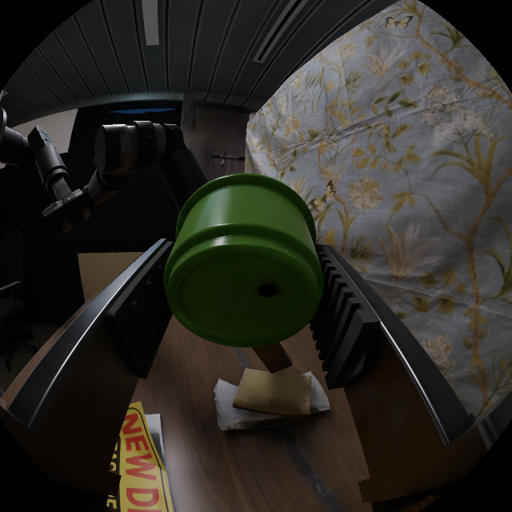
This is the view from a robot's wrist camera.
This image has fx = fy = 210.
<question>Along the line the hand is pointing, how far ahead of the fingertips does the white package near (249, 421) lie in centimetres? Return JSON.</question>
<answer>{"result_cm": 3.5}</answer>
